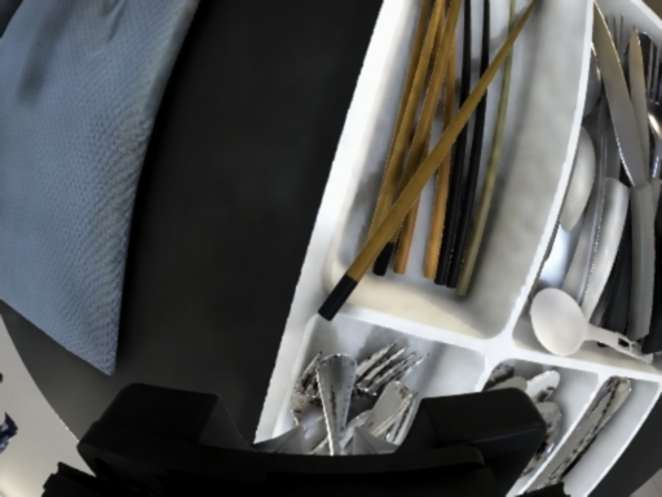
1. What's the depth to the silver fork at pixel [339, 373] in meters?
0.15
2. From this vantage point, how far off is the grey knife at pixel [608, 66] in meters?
0.11
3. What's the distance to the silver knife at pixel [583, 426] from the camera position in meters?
0.18
